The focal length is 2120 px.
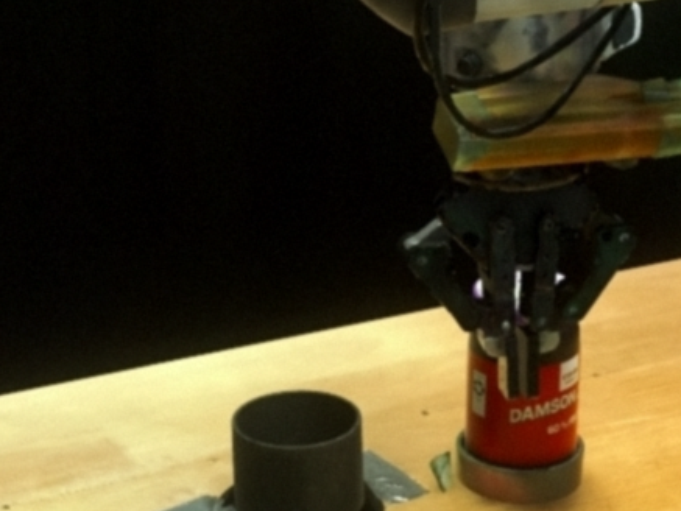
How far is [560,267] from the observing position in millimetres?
1965

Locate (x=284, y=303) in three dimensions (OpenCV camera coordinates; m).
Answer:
(-0.049, 0.042, 1.862)

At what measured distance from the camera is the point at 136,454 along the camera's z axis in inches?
54.88

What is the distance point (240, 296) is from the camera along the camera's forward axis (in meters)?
1.848

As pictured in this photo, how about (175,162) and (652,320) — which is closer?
(652,320)

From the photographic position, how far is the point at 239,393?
4.832 feet

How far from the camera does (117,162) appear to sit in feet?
5.825

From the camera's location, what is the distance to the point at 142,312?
183.2cm

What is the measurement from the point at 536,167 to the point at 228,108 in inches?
28.49

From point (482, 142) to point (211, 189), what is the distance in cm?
81.5

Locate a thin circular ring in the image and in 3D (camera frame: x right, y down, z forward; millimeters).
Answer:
(547, 482), at (130, 142, 1322)

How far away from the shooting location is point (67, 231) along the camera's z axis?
168.4cm

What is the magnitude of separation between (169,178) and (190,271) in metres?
0.089

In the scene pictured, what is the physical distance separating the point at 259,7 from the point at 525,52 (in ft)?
2.354

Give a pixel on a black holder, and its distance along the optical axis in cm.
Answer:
(295, 489), 127.1 cm

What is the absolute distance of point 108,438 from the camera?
141.4cm

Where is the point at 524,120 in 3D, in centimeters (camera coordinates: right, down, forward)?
(8.7, -6.4, 101.0)
